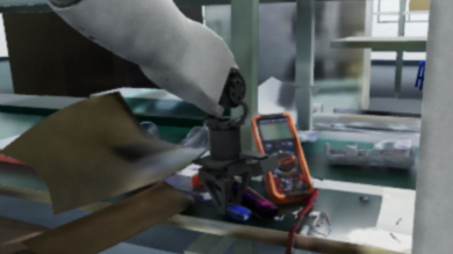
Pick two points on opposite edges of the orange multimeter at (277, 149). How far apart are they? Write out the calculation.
Physical size ~ 18.8 cm
Edges: (267, 114), (292, 201)
Apparent size = sqrt((292 - 267)**2 + (201 - 114)**2) = 91 px
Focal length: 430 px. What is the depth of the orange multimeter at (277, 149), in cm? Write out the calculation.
Depth = focal length * physical size / apparent size = 430 * 18.8 / 91 = 88.8 cm
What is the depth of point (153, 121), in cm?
162.6
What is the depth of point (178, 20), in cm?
54.2
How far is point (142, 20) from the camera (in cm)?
48.7
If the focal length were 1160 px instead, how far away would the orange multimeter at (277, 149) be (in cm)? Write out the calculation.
Depth = focal length * physical size / apparent size = 1160 * 18.8 / 91 = 239.6 cm
